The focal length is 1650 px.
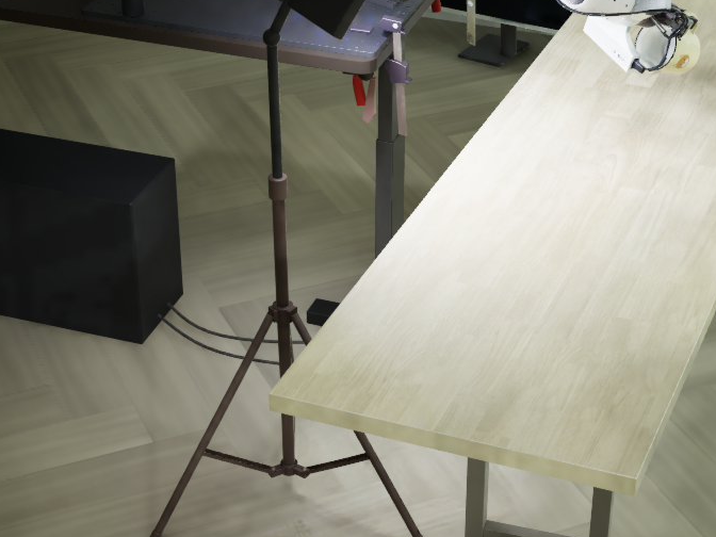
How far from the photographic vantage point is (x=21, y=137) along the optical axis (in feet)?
12.034

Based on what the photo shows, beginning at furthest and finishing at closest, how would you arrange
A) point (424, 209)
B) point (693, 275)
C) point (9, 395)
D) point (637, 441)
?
point (9, 395) → point (424, 209) → point (693, 275) → point (637, 441)

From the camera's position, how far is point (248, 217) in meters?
4.090

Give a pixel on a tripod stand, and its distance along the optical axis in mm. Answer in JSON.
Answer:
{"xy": [288, 465], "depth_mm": 3123}

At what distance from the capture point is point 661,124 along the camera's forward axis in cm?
295.9

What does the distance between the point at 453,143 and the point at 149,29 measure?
1.489 meters

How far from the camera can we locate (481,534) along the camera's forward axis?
9.771 feet

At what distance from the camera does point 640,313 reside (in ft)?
7.955

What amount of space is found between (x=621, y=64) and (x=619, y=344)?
0.730 meters

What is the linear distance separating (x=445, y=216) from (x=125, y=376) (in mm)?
1094

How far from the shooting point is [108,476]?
3.216 metres

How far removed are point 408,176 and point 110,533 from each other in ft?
4.999

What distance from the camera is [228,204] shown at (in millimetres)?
4152

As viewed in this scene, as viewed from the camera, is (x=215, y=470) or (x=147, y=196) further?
(x=147, y=196)

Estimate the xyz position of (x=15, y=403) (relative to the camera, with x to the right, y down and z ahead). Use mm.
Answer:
(-714, 281, 3428)

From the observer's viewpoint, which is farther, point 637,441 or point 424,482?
point 424,482

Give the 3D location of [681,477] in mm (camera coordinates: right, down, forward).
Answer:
(627, 406, 3195)

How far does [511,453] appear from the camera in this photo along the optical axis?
84.72 inches
